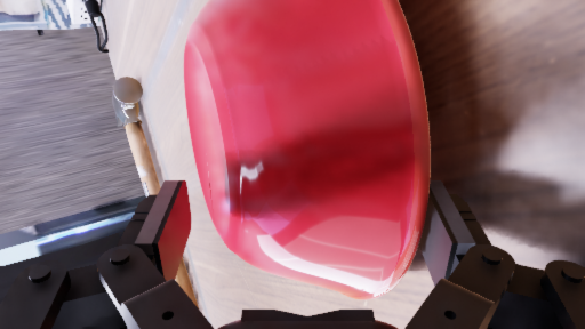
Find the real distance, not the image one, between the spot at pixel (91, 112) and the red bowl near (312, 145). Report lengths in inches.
Approx. 79.2 inches

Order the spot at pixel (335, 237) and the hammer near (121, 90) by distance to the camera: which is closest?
The spot at pixel (335, 237)

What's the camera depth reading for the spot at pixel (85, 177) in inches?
Approx. 74.5 inches

